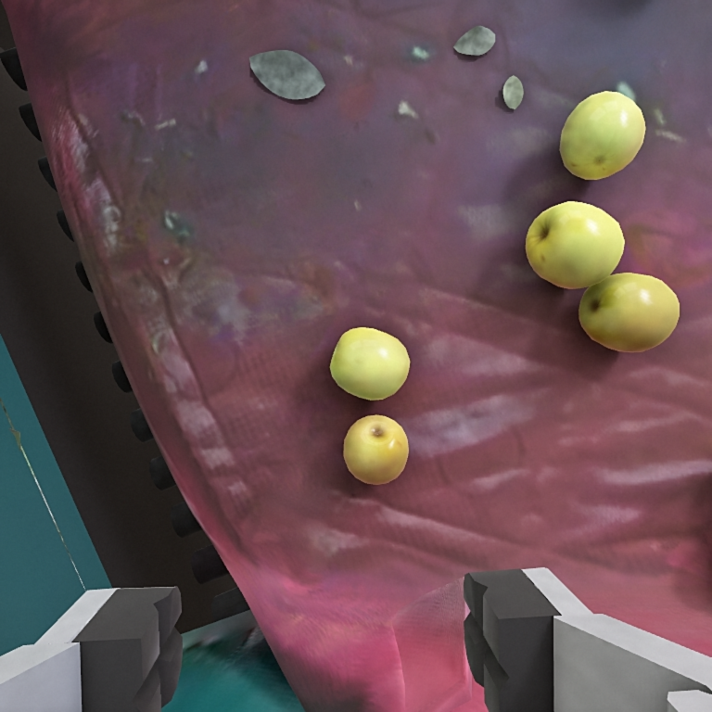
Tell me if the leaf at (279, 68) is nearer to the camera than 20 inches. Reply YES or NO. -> YES
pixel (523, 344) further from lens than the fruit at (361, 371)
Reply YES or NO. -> YES
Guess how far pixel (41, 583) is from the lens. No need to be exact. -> 20 centimeters
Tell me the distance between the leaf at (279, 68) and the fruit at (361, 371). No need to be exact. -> 14 centimeters
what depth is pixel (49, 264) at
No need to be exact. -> 35 centimeters
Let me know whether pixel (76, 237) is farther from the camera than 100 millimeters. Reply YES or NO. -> YES
